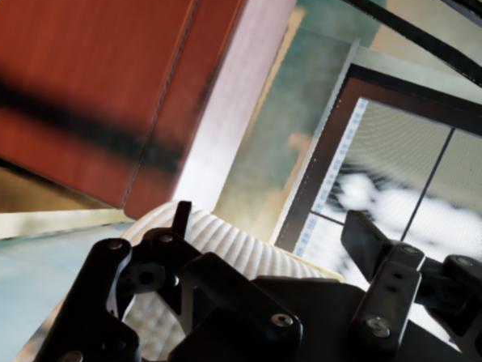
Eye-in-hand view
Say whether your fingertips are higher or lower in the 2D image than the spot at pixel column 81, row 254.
In the 2D image, the fingertips appear higher than the spot at pixel column 81, row 254.

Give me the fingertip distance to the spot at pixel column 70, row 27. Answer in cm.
Approximately 39.6 centimeters.

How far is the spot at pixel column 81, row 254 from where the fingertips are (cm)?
Roughly 29.4 centimeters.

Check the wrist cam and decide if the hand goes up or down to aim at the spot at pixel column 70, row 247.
Should be down.

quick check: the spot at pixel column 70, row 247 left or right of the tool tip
I'd say left.

